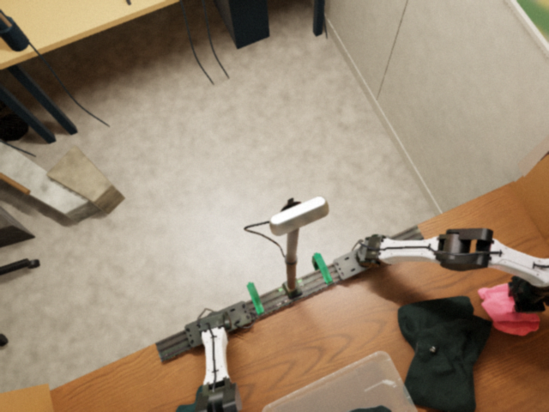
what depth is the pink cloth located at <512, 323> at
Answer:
1.41 m.
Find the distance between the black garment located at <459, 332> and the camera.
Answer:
1.43 m.
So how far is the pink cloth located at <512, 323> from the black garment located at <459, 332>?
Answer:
0.15 m.
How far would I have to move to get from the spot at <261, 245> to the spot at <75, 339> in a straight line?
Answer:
0.96 m.
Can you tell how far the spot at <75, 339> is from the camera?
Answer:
2.26 m.
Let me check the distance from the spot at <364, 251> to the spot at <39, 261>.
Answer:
1.67 m.
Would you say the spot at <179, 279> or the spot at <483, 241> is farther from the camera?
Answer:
The spot at <179, 279>.
